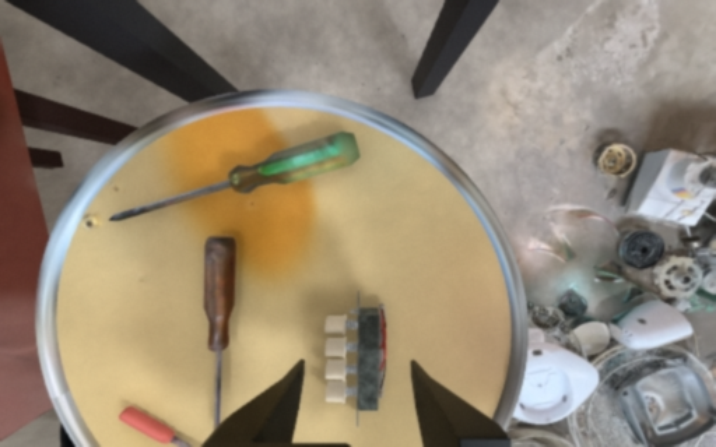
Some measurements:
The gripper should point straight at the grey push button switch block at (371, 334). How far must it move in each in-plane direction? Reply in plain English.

You'd go 10 millimetres to the right and 28 millimetres up.

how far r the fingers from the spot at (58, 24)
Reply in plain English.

The gap is 420 millimetres.

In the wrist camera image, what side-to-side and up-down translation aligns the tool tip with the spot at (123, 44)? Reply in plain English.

Shift 262 millimetres to the left and 319 millimetres up.

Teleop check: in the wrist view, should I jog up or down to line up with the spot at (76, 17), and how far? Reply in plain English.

309 millimetres up relative to the gripper axis.

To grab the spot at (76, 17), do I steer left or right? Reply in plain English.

Looks like left.

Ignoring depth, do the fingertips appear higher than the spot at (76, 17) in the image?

No.

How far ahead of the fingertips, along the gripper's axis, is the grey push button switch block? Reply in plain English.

I'd say 8 millimetres.

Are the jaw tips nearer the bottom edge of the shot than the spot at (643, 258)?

Yes.

